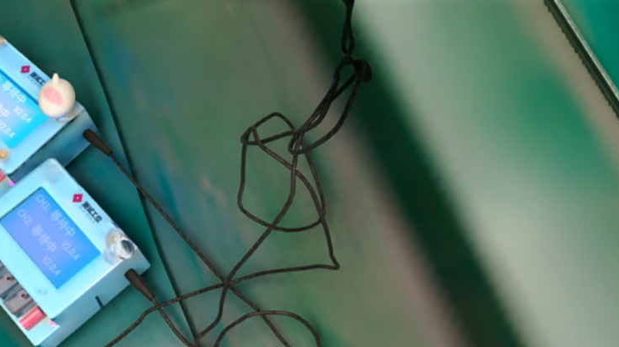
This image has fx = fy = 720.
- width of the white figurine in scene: 26 mm.
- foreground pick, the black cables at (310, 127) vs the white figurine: The black cables.
